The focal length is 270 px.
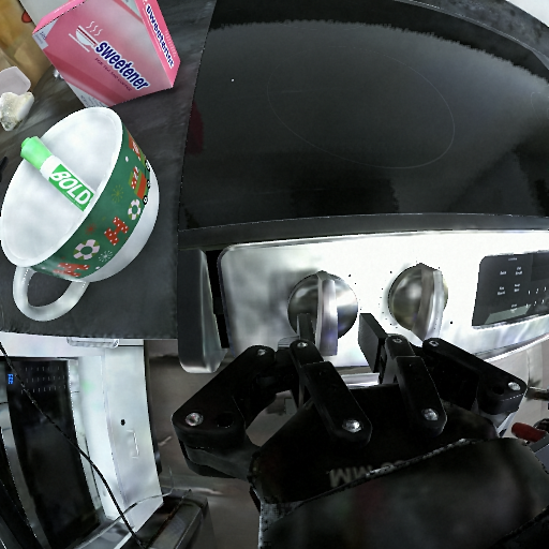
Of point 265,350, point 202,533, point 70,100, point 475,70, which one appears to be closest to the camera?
point 265,350

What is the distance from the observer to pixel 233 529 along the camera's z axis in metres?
0.868

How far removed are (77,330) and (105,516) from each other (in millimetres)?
949

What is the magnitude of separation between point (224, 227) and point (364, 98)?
19.5 centimetres

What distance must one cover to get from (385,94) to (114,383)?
952mm

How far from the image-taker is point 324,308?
6.38 inches

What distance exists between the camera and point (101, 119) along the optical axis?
0.473 feet

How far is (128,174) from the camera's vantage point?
135 millimetres

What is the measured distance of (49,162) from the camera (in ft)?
0.442

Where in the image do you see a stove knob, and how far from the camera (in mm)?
(407,295), 178 mm

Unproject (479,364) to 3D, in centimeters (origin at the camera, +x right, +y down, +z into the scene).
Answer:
(9.0, 3.9, 9.0)

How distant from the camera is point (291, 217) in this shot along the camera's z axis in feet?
0.644

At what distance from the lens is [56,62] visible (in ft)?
0.524

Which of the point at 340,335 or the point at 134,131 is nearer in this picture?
the point at 340,335

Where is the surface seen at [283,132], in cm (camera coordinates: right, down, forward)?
(0.8, -12.5, 21.6)

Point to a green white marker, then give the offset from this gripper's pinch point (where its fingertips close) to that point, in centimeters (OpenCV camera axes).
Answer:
[58,169], offset (-19.4, -11.0, -2.7)

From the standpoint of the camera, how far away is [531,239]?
18.1 cm

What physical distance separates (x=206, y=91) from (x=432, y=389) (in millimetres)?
312

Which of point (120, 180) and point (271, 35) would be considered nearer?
point (120, 180)
